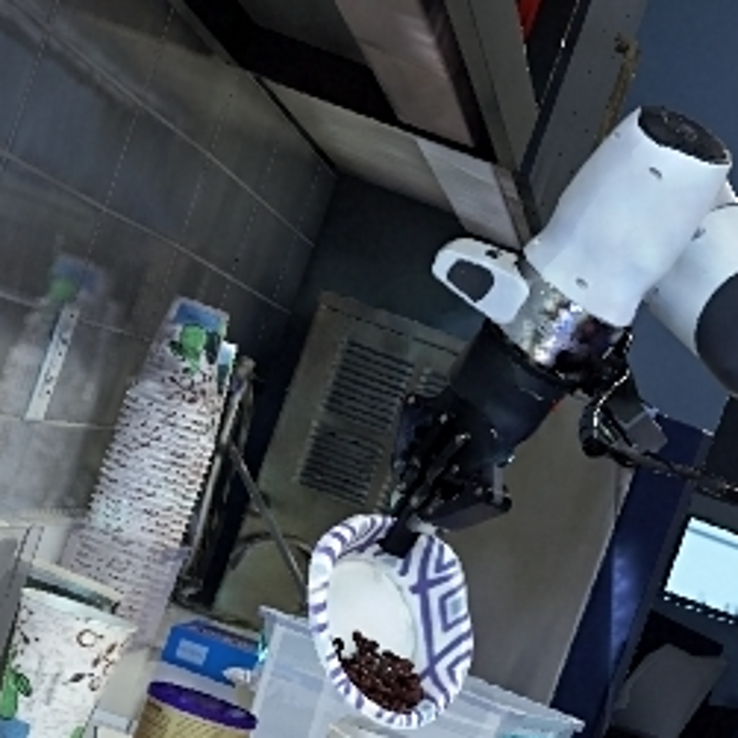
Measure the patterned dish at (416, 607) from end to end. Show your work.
Physical span ≈ 14.7 cm
Edges: (391, 518), (391, 725)
Span in pixels = 725 − 518 = 207 px
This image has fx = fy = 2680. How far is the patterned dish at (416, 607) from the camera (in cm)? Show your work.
Depth = focal length × physical span / span in pixels = 2680 × 14.7 / 207 = 190.3 cm
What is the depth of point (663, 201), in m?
1.74
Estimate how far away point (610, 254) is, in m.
1.75
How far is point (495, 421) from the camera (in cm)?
180.7
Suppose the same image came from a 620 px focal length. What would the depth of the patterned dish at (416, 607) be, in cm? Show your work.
Depth = focal length × physical span / span in pixels = 620 × 14.7 / 207 = 44.0 cm
